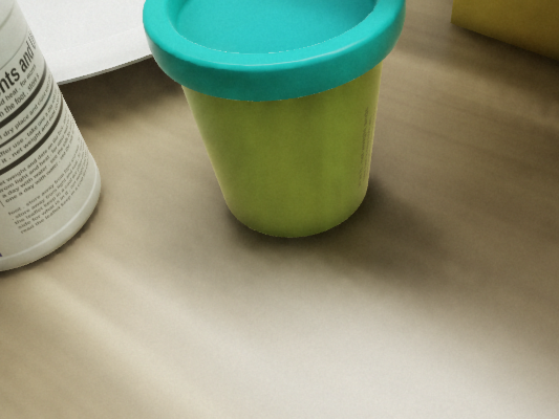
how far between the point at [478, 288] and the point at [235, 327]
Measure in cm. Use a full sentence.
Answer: A straight line from the point at [478, 288] to the point at [235, 327] would be 5.4 cm long.
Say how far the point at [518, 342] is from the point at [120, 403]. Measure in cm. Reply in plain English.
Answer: Straight-line distance, the point at [518, 342] to the point at [120, 403]: 8.2 cm.
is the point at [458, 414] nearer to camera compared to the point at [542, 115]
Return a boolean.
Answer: true
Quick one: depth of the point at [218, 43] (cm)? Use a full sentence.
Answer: The point at [218, 43] lies at roughly 11.1 cm from the camera.
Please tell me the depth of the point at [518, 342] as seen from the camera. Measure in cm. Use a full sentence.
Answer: The point at [518, 342] appears at a camera distance of 11.7 cm.
